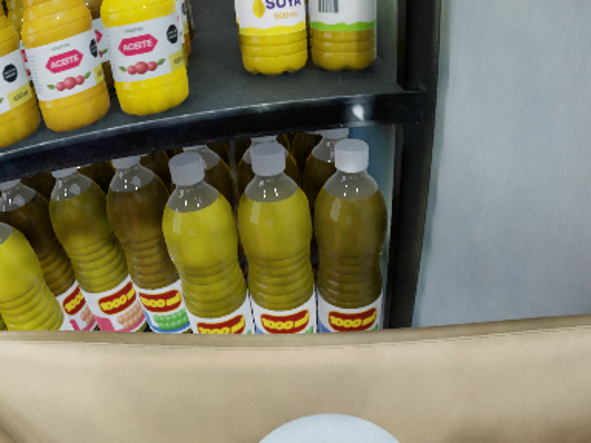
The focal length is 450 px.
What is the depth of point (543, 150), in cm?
24.4
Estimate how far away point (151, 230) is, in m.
0.508
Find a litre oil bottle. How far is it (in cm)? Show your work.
Location: (357, 298)
Opposite edges: (319, 251), (382, 251)
Span in pixels = 382 - 319 = 63 px
Physical span ~ 6.7 cm
Depth = focal length * physical span / span in pixels = 450 * 6.7 / 63 = 47.9 cm
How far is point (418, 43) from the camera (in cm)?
32.9
